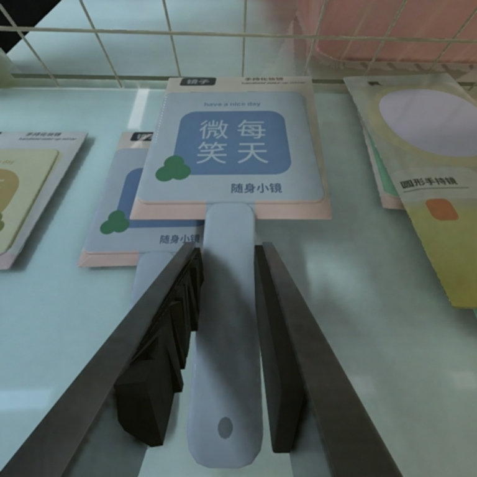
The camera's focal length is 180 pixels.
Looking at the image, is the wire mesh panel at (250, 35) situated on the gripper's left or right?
right
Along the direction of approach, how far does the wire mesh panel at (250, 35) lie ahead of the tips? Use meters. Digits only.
0.153
